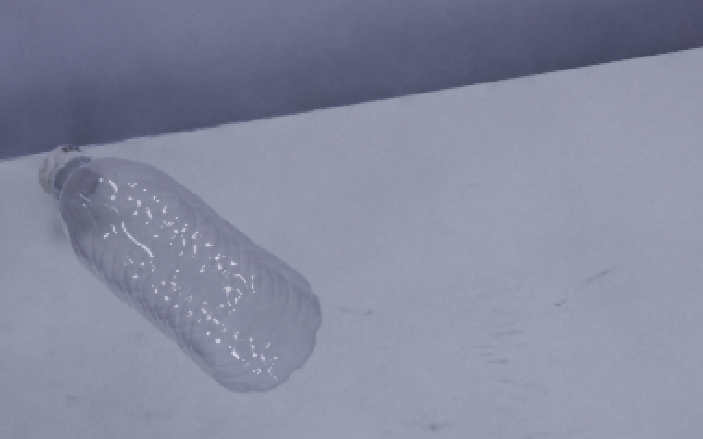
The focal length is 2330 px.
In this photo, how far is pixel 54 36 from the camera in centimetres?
134.3

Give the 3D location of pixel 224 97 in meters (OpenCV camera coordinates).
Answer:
(-0.075, -0.072, 1.376)

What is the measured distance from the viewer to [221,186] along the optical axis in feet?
4.177

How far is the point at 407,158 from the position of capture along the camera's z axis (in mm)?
1271

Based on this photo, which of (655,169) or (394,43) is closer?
(655,169)

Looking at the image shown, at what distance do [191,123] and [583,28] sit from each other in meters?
0.237

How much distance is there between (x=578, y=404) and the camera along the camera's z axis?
3.561 feet

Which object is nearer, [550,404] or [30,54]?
[550,404]

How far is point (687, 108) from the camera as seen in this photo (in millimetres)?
1276

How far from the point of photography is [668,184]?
1220mm

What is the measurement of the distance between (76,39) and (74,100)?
0.041 m

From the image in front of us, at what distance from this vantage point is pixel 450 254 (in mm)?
1194

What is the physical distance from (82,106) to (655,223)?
1.204 ft

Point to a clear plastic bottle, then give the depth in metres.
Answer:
(239, 339), 1.089 metres

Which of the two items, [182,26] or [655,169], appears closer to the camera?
[655,169]

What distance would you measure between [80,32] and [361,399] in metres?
0.344

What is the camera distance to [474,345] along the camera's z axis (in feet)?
3.711

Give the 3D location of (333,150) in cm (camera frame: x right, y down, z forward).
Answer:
(-1.0, -3.8, 128.7)
